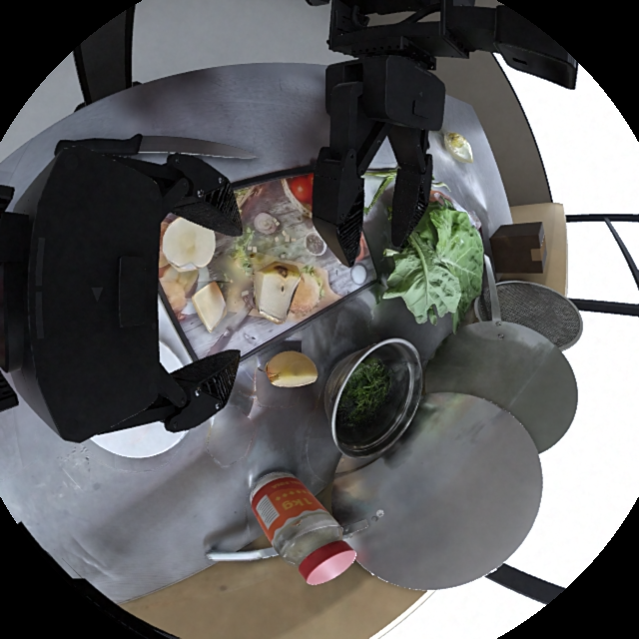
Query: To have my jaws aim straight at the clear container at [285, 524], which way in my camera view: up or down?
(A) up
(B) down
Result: (B) down
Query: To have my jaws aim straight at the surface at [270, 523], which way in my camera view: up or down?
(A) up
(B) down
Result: (B) down
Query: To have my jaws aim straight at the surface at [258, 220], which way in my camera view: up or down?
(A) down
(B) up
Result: (B) up
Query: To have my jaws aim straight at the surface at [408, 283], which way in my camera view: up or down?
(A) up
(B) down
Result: (A) up
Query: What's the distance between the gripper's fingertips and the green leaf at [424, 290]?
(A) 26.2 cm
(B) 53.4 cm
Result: (A) 26.2 cm
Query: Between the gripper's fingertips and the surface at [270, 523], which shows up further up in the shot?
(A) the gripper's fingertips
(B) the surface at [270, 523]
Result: (A) the gripper's fingertips
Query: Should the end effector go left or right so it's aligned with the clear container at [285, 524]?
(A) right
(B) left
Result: (A) right
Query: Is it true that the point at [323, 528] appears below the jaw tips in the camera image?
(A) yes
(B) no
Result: (A) yes
